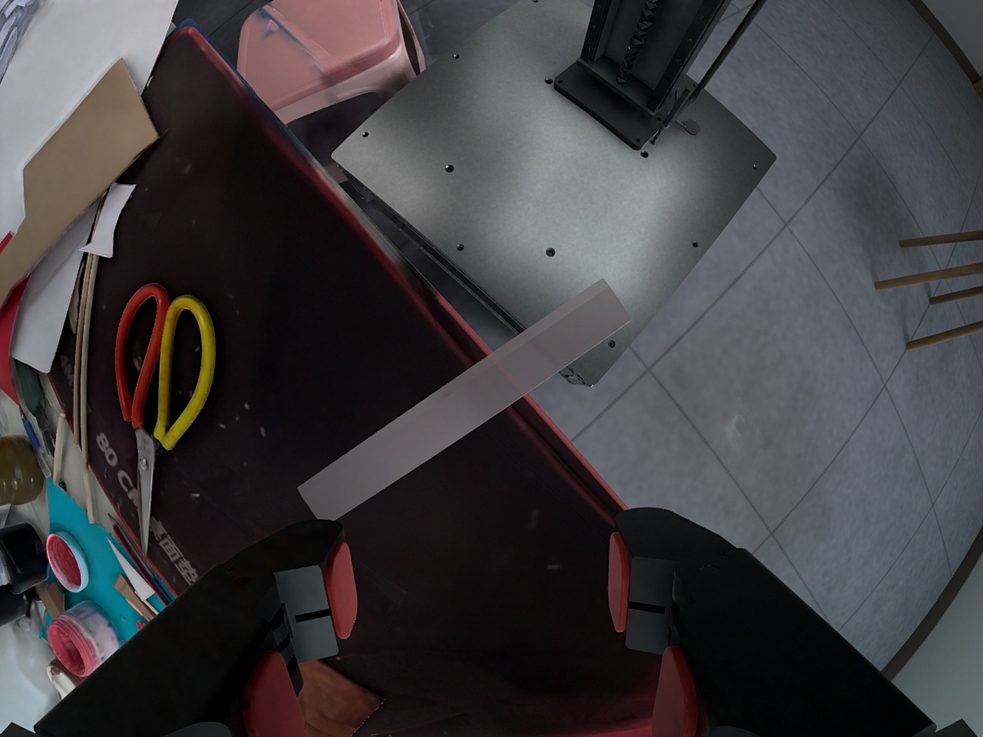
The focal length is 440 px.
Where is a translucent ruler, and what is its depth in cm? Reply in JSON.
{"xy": [474, 398], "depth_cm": 22.7}
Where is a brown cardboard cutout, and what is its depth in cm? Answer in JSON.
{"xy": [80, 150], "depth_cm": 21.3}
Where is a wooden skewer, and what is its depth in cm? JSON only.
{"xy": [75, 404], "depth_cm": 23.6}
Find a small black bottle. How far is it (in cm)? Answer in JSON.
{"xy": [26, 537], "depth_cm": 23.0}
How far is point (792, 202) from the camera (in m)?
0.972
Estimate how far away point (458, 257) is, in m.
0.570
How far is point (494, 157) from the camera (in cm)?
57.1
